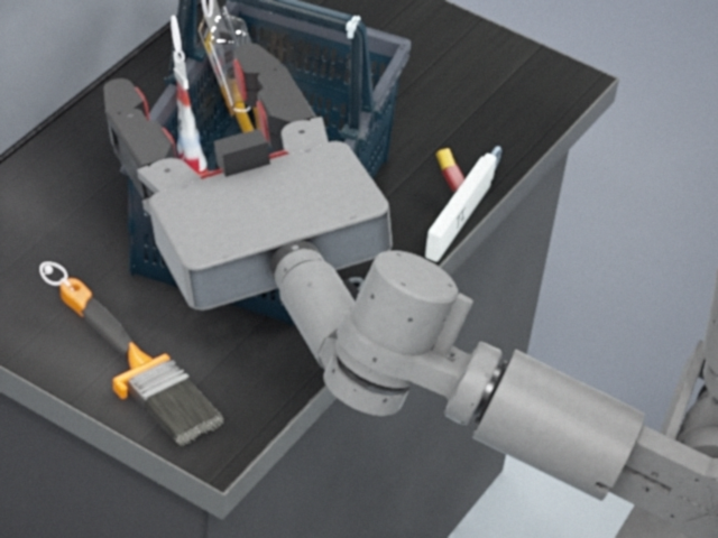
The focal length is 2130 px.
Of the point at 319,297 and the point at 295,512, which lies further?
the point at 295,512

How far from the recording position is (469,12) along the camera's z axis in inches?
96.77

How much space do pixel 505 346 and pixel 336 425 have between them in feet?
1.526

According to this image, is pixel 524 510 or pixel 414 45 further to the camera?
pixel 524 510

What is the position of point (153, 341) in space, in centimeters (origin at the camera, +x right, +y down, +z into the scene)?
(-19.7, 6.9, 203.6)

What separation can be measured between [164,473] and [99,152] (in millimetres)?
431

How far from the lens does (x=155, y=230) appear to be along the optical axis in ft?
5.772

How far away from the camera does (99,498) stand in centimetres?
207.0

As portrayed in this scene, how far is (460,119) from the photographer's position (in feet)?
7.603

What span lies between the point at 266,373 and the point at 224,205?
320 mm

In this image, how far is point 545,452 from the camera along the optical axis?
1.534 m

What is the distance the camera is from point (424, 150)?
227.4 centimetres

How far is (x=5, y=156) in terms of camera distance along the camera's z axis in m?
2.201

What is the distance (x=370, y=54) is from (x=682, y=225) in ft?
3.911

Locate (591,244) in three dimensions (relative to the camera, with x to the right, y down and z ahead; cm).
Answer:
(35.0, -3.6, 319.9)

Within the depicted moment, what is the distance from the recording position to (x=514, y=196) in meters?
2.252

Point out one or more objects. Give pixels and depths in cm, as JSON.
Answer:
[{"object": "dark blue crate", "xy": [359, 133], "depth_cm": 203.3}]

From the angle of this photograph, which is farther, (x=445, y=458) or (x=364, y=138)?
(x=445, y=458)
